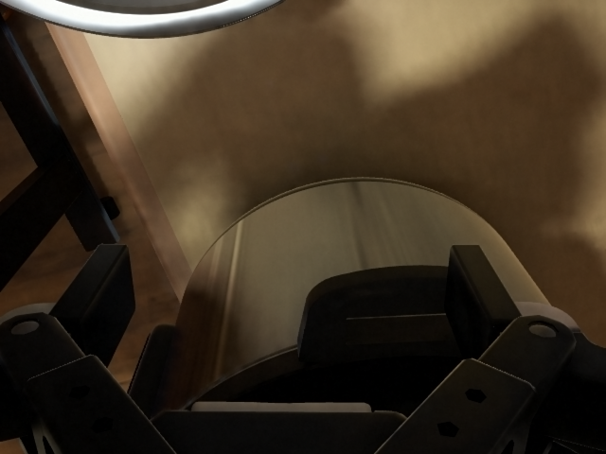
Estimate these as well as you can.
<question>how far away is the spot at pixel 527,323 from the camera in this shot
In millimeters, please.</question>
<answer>about 110 mm</answer>
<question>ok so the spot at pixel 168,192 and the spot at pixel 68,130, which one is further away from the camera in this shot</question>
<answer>the spot at pixel 68,130</answer>
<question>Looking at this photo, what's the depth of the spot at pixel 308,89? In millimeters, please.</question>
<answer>about 400 mm</answer>
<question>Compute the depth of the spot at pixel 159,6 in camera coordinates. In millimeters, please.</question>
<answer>about 231 mm</answer>
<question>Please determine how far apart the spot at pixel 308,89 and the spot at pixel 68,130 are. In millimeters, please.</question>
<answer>about 940 mm</answer>
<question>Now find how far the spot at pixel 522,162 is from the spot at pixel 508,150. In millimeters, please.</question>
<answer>about 15 mm</answer>
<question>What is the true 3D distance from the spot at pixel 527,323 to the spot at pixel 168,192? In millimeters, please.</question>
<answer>about 358 mm</answer>
